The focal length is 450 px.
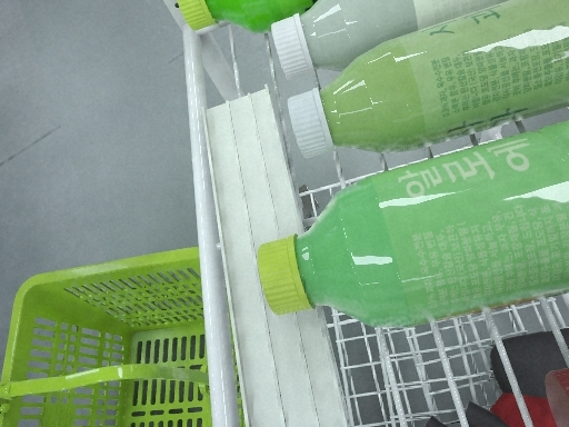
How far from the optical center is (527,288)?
15.0cm

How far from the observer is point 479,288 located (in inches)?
5.90

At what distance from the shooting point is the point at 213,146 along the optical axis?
0.846 ft

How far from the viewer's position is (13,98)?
0.970m

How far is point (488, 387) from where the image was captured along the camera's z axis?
50.4cm

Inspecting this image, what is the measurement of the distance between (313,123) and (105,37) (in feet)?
3.048

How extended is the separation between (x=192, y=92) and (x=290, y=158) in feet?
0.281

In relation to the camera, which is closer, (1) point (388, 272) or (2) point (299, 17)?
(1) point (388, 272)

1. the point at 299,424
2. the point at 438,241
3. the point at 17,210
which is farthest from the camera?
the point at 17,210

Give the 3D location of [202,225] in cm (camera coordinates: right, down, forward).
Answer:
(-4.5, 0.6, 24.4)

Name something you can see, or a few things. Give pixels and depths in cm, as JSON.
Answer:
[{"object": "light green bottle", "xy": [425, 265], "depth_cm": 14.8}, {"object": "green basket", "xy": [68, 310], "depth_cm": 55.5}, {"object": "pale green bottle", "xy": [395, 107], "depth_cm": 19.1}]

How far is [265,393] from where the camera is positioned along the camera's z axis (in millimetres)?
194

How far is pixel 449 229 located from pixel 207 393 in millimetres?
317

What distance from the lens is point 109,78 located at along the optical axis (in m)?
0.908

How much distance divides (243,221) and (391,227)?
99 millimetres

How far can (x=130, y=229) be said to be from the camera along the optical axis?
28.95 inches

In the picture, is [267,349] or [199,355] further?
[199,355]

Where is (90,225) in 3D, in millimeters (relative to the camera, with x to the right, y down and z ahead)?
(-333, 20, 763)
